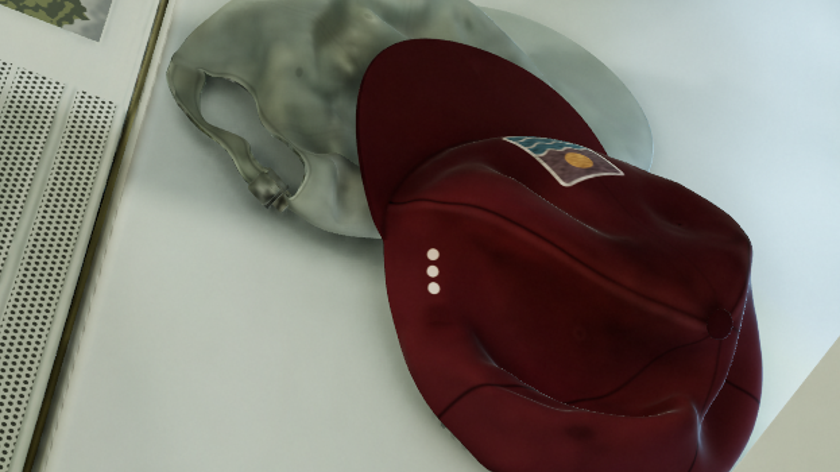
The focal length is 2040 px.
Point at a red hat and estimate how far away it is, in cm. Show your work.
Position in the image: (511, 264)
Edge pixels: (385, 280), (752, 248)
Span in the image = √((752 - 385)² + (280 - 248)²) = 368 px
Real span ≈ 17.8 cm
Distance = focal length · real span / span in the image = 2040 · 17.8 / 368 = 98.7 cm
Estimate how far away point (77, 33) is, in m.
1.339
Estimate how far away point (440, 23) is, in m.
1.139
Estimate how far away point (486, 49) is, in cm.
114.2
